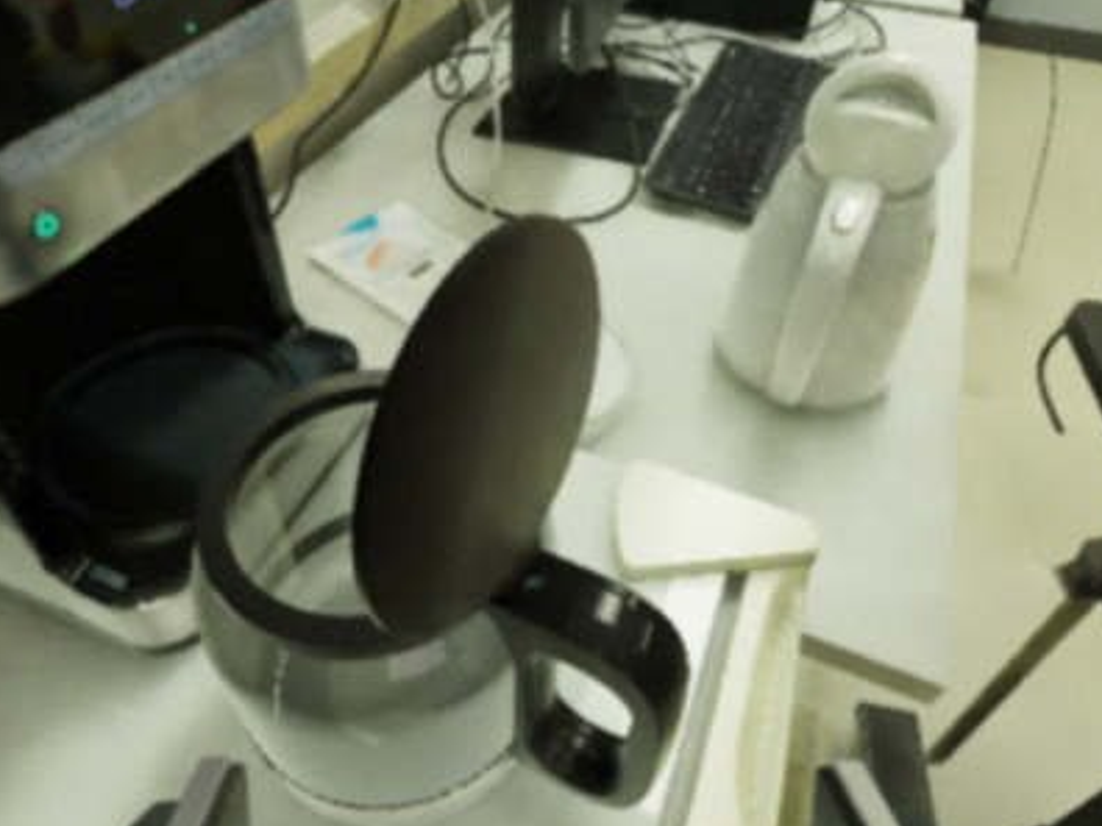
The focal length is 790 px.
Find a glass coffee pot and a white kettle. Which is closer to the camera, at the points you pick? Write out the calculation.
Glass coffee pot: pixel (371, 643), depth ≈ 24.3 cm
White kettle: pixel (836, 271), depth ≈ 55.0 cm
Compare the depths: 24.3 < 55.0
Answer: glass coffee pot
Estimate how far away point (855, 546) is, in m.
0.59
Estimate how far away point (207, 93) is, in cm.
30.1
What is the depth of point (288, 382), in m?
0.47
